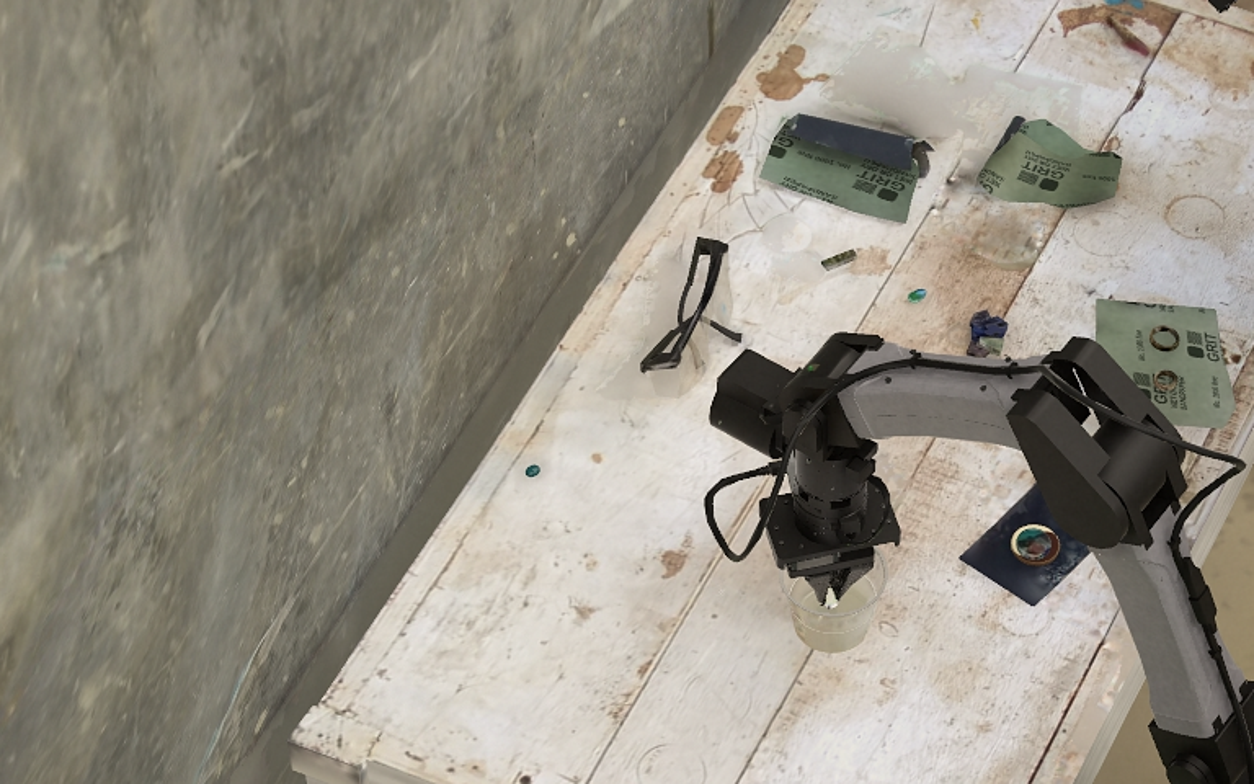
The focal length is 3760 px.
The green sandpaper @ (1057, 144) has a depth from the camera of 3.44 metres.
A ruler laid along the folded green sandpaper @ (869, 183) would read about 0.14 metres.
